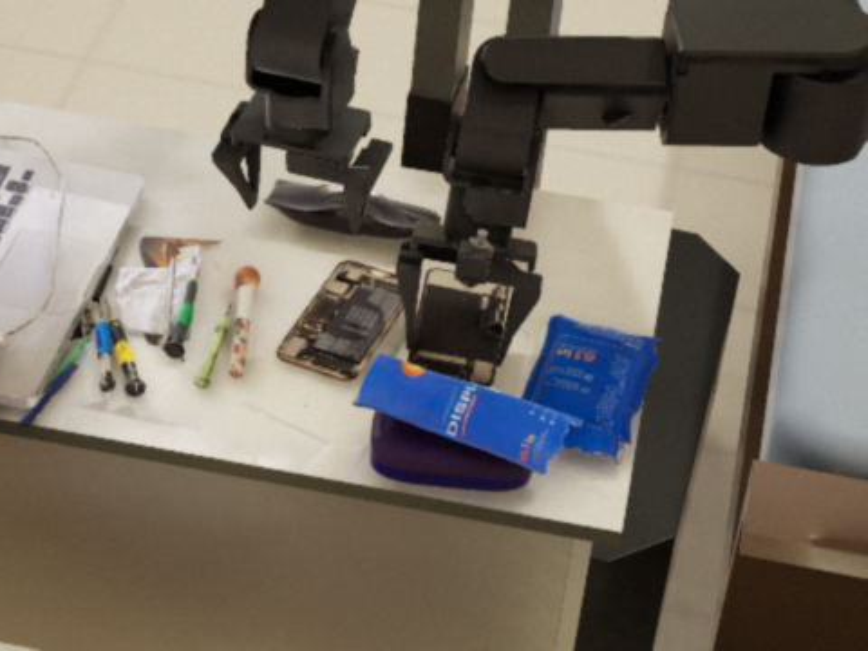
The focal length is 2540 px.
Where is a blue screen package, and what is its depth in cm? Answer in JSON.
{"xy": [590, 378], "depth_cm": 212.5}
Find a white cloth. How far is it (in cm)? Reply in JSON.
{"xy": [136, 306], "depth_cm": 219.4}
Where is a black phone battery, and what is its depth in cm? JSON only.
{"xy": [351, 330], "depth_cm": 217.9}
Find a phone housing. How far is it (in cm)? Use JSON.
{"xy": [301, 357], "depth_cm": 215.3}
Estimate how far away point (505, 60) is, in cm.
204.5
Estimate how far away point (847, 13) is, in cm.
205.9
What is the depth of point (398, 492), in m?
2.037
